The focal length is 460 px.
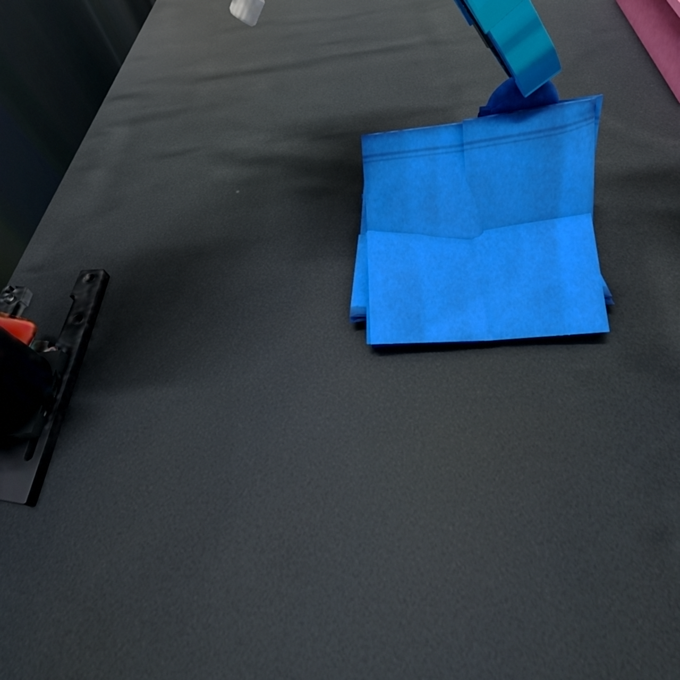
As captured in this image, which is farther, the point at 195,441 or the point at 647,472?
the point at 195,441

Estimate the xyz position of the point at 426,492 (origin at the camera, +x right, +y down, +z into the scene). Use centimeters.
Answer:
(5.2, 9.1, 27.3)

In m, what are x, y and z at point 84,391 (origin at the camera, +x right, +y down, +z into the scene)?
(-0.196, 0.039, 0.350)

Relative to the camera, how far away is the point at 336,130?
49.0cm

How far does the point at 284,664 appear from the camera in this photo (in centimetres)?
23.7

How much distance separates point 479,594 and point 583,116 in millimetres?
296

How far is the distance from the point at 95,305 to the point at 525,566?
372 millimetres

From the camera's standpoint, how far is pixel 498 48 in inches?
10.48

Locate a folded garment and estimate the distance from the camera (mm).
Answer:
(492, 195), 319 mm

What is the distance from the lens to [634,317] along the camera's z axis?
0.317 m

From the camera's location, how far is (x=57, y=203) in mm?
491

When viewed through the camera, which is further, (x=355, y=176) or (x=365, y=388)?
(x=355, y=176)

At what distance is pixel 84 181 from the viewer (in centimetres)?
50.7

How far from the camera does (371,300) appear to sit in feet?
1.064

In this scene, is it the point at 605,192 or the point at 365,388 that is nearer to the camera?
the point at 365,388

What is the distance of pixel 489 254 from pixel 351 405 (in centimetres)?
14.4

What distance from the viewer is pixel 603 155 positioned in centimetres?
41.0

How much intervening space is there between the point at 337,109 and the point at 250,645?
0.502 meters
